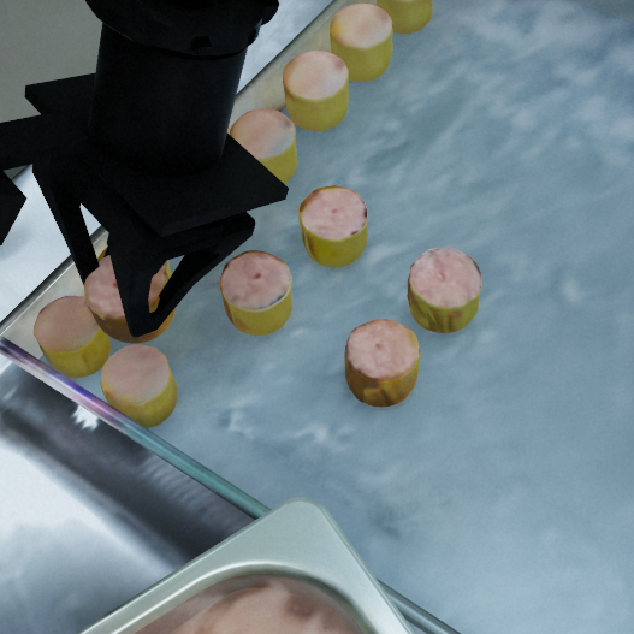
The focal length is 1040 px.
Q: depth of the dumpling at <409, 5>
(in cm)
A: It's roughly 65.7 centimetres from the lens.
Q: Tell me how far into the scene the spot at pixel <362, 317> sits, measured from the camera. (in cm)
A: The spot at pixel <362, 317> sits about 57.0 centimetres away.
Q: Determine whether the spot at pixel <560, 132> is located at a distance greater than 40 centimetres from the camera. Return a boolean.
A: true
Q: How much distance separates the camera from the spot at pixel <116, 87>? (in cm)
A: 39.9 centimetres or so.
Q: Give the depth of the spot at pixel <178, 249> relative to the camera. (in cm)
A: Estimated at 43.3 centimetres.
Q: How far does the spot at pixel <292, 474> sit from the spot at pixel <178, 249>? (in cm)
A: Around 14.8 centimetres, point to point.
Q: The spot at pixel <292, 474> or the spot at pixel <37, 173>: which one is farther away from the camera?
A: My answer is the spot at pixel <292, 474>.
